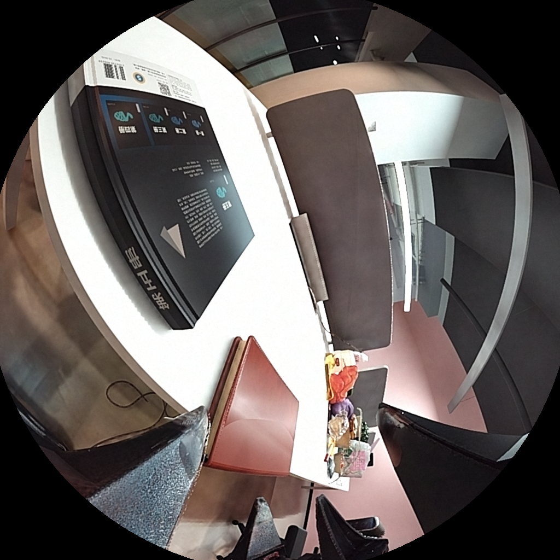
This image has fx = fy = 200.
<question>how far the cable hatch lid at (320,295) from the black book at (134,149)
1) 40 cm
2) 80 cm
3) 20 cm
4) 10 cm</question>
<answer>2</answer>
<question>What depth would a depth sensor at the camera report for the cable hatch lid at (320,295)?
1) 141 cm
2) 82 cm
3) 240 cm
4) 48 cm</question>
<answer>2</answer>
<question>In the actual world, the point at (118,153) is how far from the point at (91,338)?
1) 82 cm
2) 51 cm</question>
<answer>1</answer>
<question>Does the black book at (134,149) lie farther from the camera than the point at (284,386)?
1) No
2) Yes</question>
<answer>1</answer>
